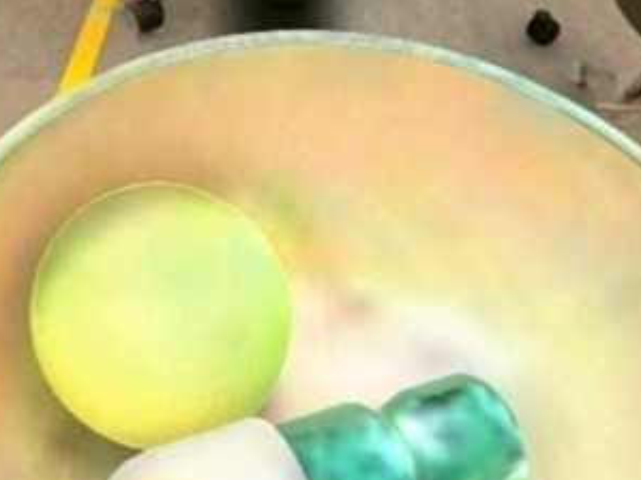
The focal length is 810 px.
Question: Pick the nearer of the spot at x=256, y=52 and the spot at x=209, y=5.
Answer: spot at x=256, y=52

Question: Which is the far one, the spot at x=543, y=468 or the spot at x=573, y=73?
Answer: spot at x=573, y=73

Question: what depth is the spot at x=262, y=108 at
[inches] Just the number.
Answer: 5.5

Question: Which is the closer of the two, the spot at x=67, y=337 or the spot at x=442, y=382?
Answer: spot at x=67, y=337

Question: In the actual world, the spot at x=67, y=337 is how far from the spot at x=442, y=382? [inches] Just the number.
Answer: 2.3

